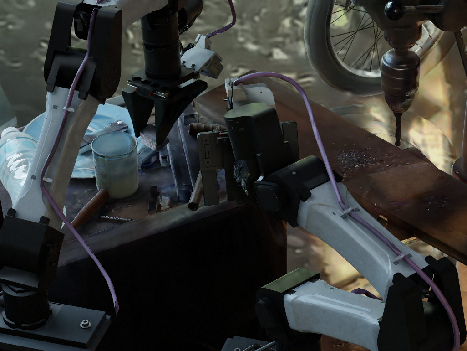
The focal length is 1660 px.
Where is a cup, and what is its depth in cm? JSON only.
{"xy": [123, 169], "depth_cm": 257.9}
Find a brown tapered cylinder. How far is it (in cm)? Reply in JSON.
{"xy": [91, 209], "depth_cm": 256.4}
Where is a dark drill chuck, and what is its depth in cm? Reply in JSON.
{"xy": [401, 89], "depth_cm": 225.6}
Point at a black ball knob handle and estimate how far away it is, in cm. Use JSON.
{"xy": [448, 15], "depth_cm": 213.2}
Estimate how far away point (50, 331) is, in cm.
232.9
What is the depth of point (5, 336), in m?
2.337
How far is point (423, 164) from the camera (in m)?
2.425
